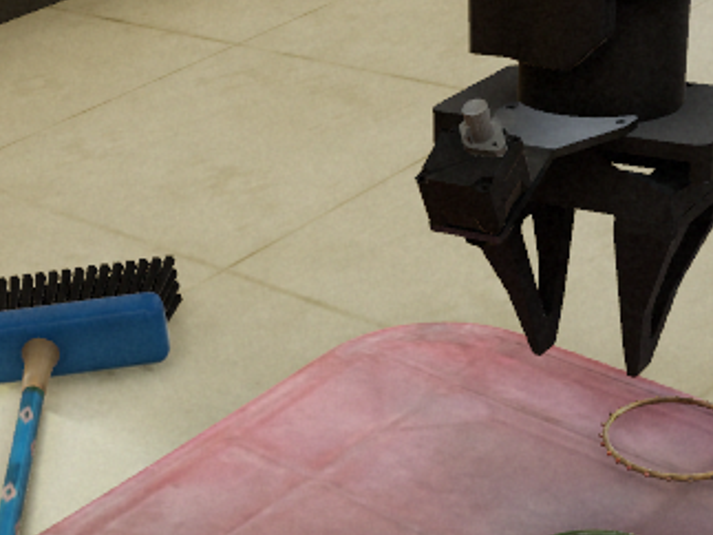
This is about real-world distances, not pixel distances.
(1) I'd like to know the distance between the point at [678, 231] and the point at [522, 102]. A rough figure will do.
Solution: Roughly 7 centimeters.
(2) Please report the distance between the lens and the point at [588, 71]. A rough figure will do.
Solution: The depth is 48 centimeters.
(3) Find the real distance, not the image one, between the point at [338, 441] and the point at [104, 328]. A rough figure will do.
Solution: That's roughly 96 centimeters.
